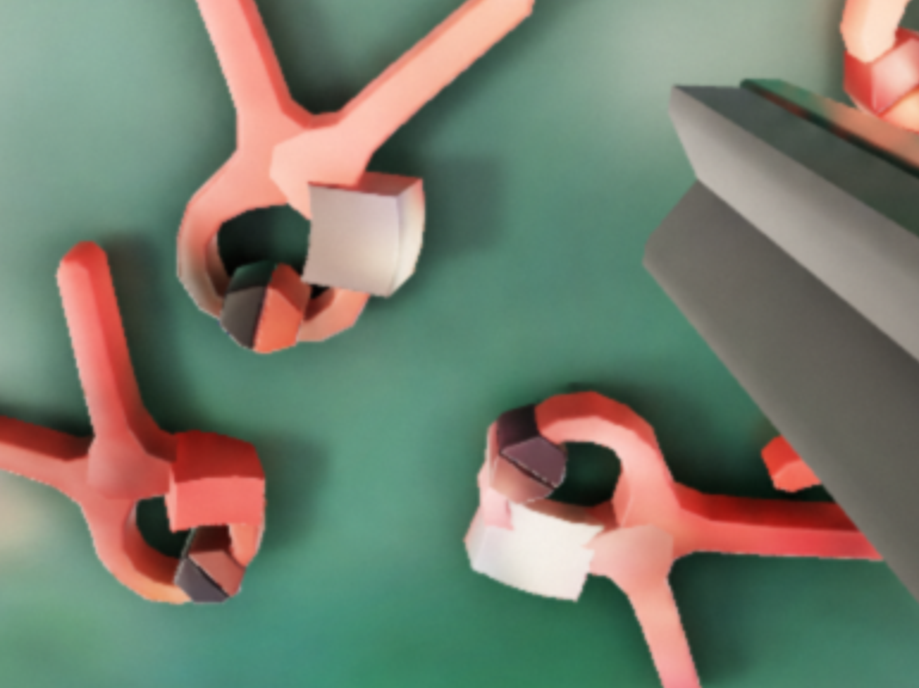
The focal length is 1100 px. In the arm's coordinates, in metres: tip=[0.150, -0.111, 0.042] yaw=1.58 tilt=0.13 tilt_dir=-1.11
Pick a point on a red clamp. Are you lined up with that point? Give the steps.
Red clamp: pixel (106, 488)
Where the gripper would land: (366, 3)
Gap right in the image ≈ -0.054 m
Gap up in the image ≈ -0.113 m
Image right, in the arm's axes = (cos(yaw), sin(yaw)) = (cos(1.58), sin(1.58)) = (-0.009, 1.000)
Image up, in the arm's axes = (-sin(yaw), cos(yaw)) = (-1.000, -0.009)
Move = gap right × image right + gap up × image up = -0.054 × (-0.009, 1.000) + (-0.113) × (-1.000, -0.009) = (0.113, -0.053) m
New position = tip + move = (0.150, -0.111) + (0.113, -0.053) = (0.263, -0.164) m
Length of the move = √(0.113² + (-0.053)²) = 0.125 m
Lined up (within 0.02 m)? 0.125 ≥ 0.02, so no
